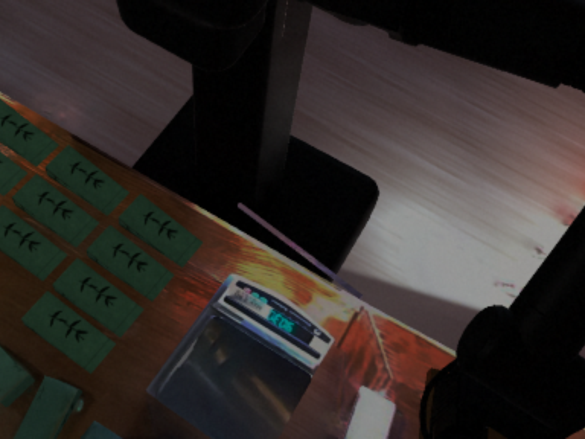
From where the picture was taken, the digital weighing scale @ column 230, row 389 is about 97.6 centimeters away.
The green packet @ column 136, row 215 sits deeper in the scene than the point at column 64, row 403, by 15.0 centimeters.
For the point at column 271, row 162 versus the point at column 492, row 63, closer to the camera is the point at column 492, row 63.
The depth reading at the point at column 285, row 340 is 103.0 centimeters.
